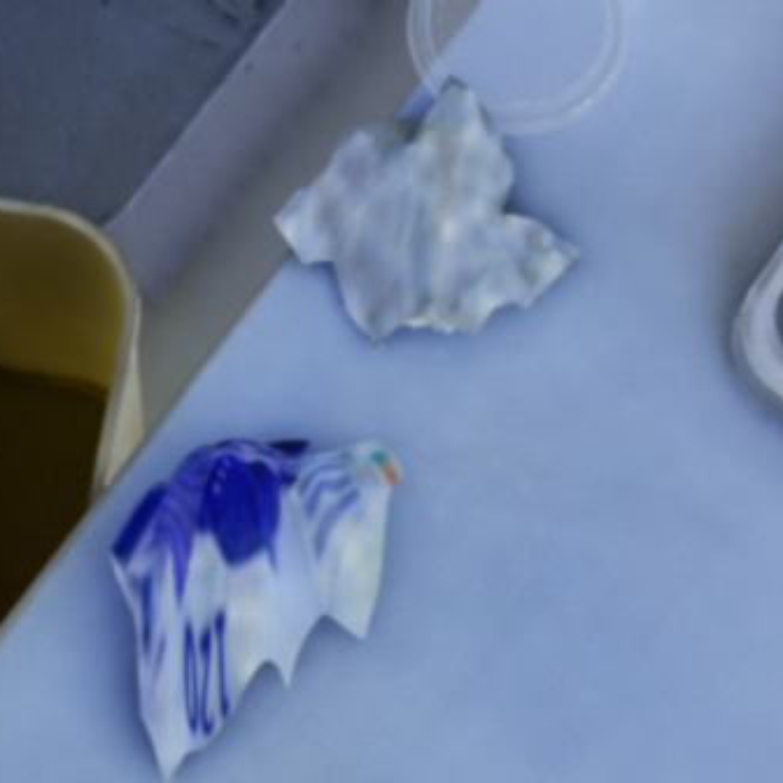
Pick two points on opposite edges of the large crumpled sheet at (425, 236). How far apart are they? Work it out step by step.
Physical size ≈ 9.6 cm
Endpoints: (353, 126), (483, 323)
Size in pixels = √((483 − 353)² + (323 − 126)²) = 236 px
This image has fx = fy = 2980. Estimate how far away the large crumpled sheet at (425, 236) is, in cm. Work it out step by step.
Distance from the camera = focal length × physical size ÷ size in pixels = 2980 × 9.6 ÷ 236 = 121.2 cm
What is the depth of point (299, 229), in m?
1.150
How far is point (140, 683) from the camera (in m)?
1.096
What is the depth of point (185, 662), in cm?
109.7
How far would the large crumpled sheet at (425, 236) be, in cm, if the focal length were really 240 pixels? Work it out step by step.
Distance from the camera = focal length × physical size ÷ size in pixels = 240 × 9.6 ÷ 236 = 9.8 cm
